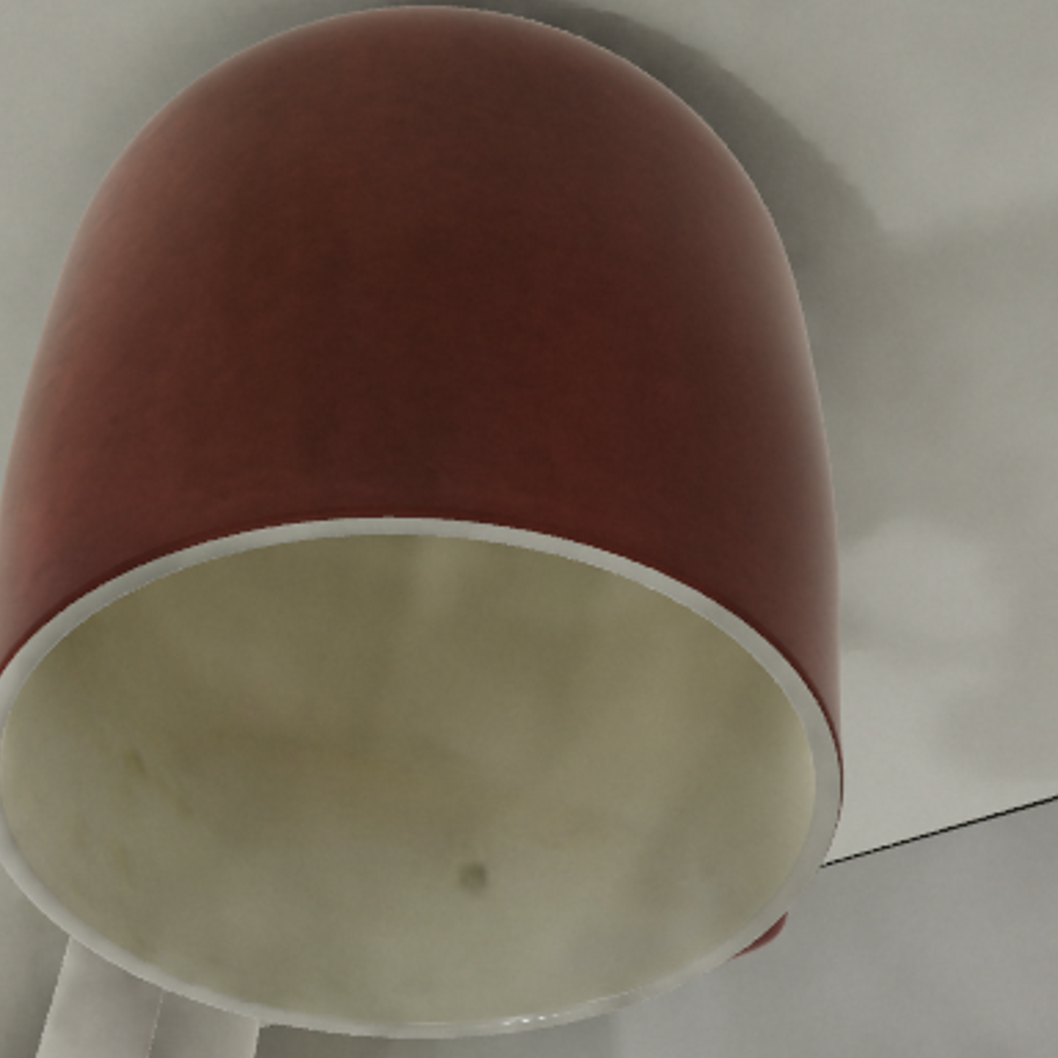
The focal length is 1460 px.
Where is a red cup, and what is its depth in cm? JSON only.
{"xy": [263, 533], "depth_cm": 10.8}
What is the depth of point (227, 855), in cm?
16.6
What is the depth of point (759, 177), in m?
0.192
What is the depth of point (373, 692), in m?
0.196
